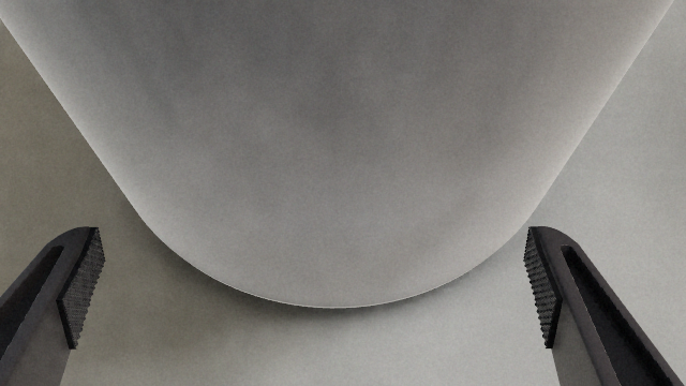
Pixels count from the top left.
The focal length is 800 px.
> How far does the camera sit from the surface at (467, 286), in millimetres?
298 mm
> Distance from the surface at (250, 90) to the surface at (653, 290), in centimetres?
20.6 cm
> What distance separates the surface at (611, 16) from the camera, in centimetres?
15.2 cm
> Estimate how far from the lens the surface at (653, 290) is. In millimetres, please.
297 mm
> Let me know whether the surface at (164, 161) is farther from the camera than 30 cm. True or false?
False
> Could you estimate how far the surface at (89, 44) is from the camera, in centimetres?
15.3 cm
